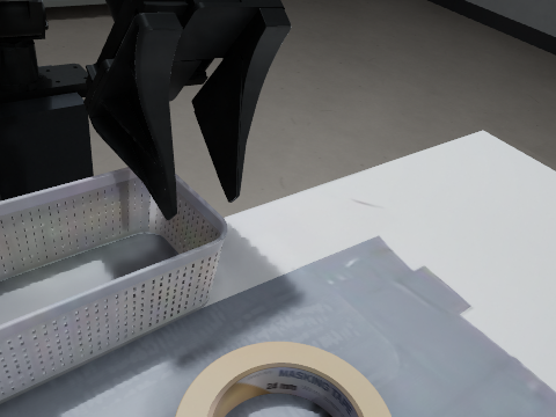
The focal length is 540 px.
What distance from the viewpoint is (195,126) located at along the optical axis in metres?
2.062

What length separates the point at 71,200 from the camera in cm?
34.6

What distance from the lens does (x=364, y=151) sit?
2087mm

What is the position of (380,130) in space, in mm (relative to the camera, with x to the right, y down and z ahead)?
(433, -330, 2249)

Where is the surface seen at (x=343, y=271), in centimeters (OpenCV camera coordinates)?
(4.8, 4.6, 39.4)

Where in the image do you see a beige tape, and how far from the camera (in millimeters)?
(261, 359), 293 millimeters

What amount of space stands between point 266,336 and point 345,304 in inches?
2.49

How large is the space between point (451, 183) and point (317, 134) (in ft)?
5.412

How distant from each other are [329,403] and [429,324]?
0.104 meters

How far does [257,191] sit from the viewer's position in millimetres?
1775

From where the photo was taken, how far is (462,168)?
0.541 m

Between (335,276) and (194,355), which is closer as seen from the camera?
(194,355)

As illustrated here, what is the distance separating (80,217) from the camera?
357mm

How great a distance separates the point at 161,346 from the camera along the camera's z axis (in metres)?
0.322

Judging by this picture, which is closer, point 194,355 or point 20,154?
point 194,355

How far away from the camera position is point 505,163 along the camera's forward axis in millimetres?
562

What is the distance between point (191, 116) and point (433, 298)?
184.7 cm

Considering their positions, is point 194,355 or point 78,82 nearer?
point 194,355
